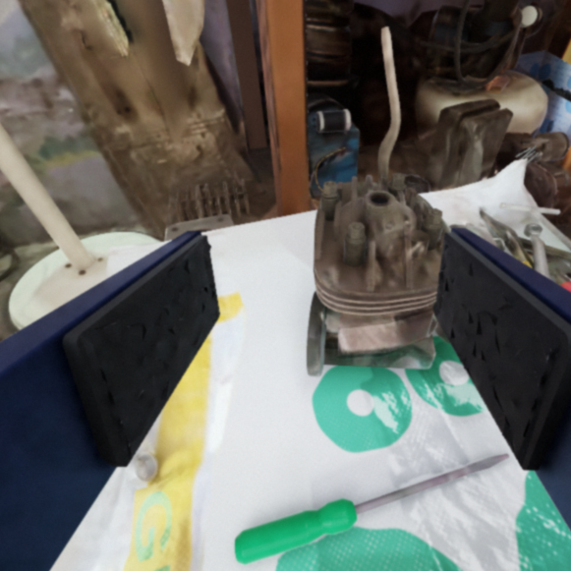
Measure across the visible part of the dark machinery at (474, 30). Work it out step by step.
True size ≈ 24.3 cm
Endpoints: (430, 31), (540, 29)
Size in the image = sqrt((540 - 430)^2 + (31 - 29)^2) = 110 px
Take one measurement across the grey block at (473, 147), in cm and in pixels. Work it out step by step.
True size ≈ 12.5 cm
Endpoints: (433, 138), (497, 153)
Size in the image = sqrt((497 - 433)^2 + (153 - 138)^2) = 66 px
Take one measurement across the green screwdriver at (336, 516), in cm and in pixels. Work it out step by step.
True size ≈ 21.0 cm
Endpoints: (235, 550), (500, 462)
Size in the image = sqrt((500 - 235)^2 + (550 - 462)^2) = 279 px
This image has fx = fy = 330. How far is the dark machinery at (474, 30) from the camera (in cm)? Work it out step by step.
Distance from the camera = focal length * true size / size in the image = 330 * 24.3 / 110 = 72.9 cm
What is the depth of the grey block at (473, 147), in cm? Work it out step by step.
Distance from the camera = focal length * true size / size in the image = 330 * 12.5 / 66 = 62.5 cm
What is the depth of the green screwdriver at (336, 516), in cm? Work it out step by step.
Distance from the camera = focal length * true size / size in the image = 330 * 21.0 / 279 = 24.8 cm
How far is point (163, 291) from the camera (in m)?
0.066
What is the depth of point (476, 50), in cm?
65.9
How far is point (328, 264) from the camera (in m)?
0.245
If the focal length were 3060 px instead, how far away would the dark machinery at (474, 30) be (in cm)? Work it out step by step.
Distance from the camera = focal length * true size / size in the image = 3060 * 24.3 / 110 = 676.0 cm
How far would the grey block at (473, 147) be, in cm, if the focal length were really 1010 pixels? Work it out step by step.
Distance from the camera = focal length * true size / size in the image = 1010 * 12.5 / 66 = 191.3 cm
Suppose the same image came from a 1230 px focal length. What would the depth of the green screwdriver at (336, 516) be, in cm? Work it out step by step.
Distance from the camera = focal length * true size / size in the image = 1230 * 21.0 / 279 = 92.6 cm
